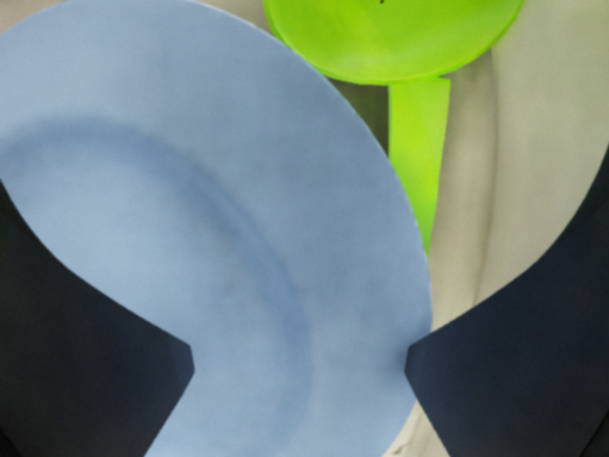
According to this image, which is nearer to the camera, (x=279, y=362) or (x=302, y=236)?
(x=302, y=236)

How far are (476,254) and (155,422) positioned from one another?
148mm

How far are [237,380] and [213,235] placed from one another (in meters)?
0.066

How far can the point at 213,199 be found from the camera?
9.1cm

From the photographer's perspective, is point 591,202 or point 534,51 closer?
point 591,202

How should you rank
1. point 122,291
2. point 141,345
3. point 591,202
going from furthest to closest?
point 122,291
point 141,345
point 591,202

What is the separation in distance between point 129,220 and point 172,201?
0.068 ft

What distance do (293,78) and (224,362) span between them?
0.363 feet

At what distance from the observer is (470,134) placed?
11.8 centimetres

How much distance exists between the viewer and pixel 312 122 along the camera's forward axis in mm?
75

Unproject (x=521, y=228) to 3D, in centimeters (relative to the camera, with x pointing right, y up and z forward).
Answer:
(9.3, 0.0, 10.4)

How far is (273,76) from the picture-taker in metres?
0.072

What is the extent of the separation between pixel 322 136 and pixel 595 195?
0.209 feet

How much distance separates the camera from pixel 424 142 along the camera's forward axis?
4.06 inches

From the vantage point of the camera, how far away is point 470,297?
0.135 m

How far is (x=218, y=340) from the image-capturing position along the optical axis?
0.114 m

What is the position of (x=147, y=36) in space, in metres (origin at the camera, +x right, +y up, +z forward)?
(-0.045, 0.055, 0.065)

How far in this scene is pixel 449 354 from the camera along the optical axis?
0.208 ft

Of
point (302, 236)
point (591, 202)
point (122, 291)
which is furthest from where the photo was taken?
point (122, 291)

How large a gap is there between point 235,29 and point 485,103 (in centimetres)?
11.7

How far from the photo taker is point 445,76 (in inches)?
4.42

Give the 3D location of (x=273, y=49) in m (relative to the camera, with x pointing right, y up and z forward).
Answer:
(-0.008, 0.047, 0.068)

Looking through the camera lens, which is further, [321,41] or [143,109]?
[321,41]
